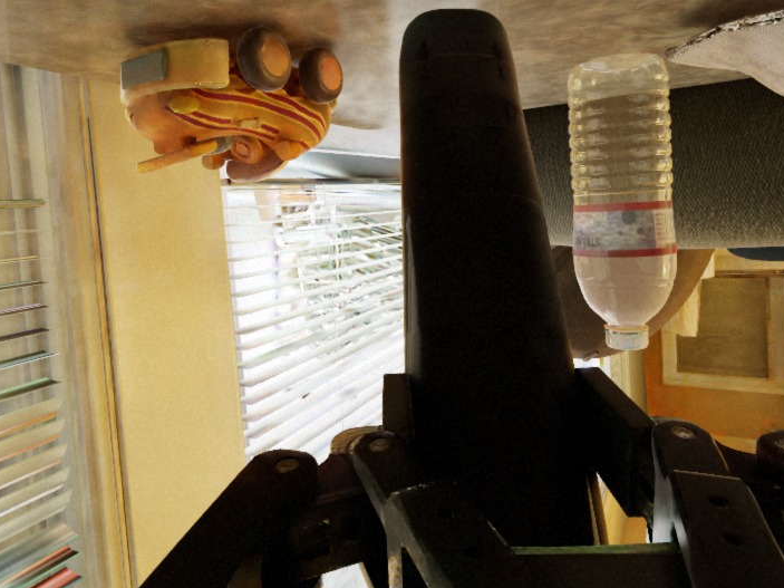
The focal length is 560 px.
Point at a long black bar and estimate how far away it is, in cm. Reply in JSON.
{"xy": [454, 270], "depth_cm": 16.6}
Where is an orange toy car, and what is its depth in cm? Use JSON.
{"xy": [190, 113], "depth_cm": 26.0}
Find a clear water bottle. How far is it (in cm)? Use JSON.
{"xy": [636, 115], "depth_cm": 34.9}
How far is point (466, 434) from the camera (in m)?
0.14
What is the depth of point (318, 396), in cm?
72.6
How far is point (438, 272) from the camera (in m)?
0.17
